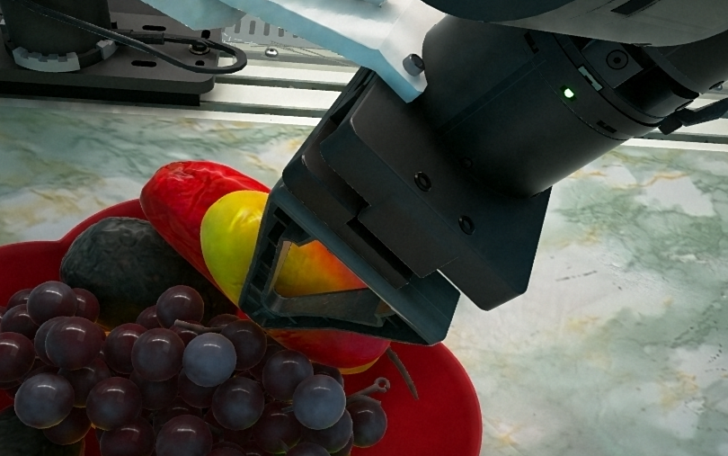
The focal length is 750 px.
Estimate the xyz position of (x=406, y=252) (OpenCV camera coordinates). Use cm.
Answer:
(1.1, 0.6, 19.1)

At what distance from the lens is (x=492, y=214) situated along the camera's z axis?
0.645ft

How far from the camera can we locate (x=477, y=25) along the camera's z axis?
184mm

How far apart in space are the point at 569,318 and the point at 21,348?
10.82 inches

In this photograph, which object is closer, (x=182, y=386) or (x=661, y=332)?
(x=182, y=386)

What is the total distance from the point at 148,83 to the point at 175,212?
8.49 inches

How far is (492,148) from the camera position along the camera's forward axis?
0.622 ft

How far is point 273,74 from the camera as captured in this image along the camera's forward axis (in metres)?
0.532

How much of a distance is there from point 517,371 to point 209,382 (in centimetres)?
18.9

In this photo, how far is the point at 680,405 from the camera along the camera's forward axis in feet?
1.266

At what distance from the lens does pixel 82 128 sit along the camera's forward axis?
474mm

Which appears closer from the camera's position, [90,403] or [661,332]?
[90,403]

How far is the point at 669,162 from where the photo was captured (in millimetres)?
512

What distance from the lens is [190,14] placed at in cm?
20.9

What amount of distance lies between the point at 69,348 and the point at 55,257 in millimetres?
108

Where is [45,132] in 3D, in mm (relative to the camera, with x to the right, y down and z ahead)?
(-196, -59, 468)

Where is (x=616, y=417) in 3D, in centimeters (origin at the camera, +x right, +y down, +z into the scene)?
(12.8, 9.6, 37.7)

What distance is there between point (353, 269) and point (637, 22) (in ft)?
0.352

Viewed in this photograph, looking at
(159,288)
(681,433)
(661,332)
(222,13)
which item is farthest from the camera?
(661,332)

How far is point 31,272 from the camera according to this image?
0.352m

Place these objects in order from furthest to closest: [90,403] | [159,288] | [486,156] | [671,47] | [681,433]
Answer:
[681,433] > [159,288] > [90,403] > [486,156] > [671,47]

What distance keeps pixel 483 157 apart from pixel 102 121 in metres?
0.352

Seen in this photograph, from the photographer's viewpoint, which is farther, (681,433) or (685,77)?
(681,433)
